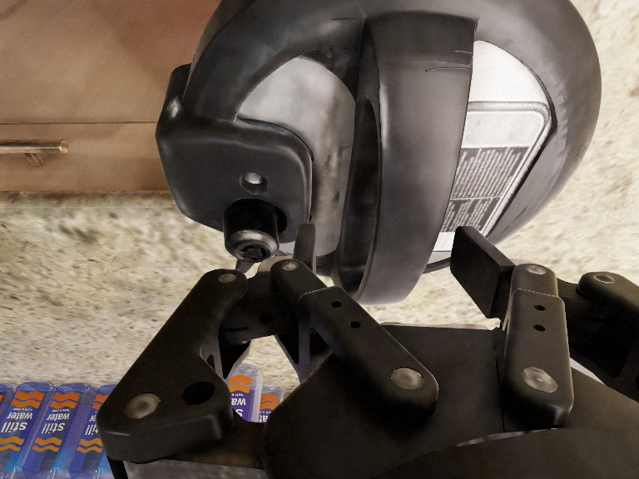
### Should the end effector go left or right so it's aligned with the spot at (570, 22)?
right

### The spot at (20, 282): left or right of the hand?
left

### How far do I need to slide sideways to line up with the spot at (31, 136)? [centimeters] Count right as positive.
-33.0

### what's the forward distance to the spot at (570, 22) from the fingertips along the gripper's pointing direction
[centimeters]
1.8

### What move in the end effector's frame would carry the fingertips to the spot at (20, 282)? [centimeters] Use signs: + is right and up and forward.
[-32.9, -12.9, 18.0]

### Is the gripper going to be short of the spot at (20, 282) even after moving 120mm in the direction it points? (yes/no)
Yes.

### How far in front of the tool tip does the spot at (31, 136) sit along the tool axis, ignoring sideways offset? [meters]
0.260

